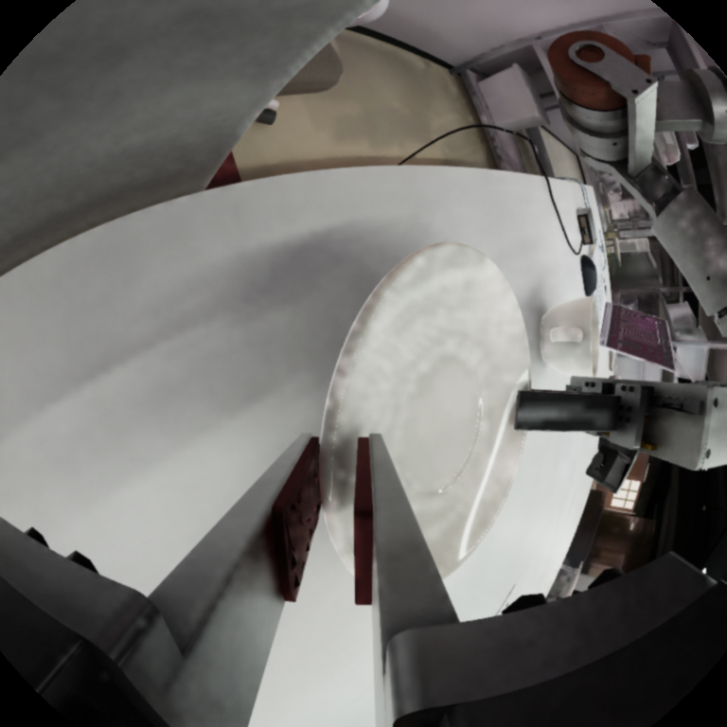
Getting the fingertips onto the white cup @ (575, 332) requires moving 213mm to the right, 52mm up and 179mm forward.
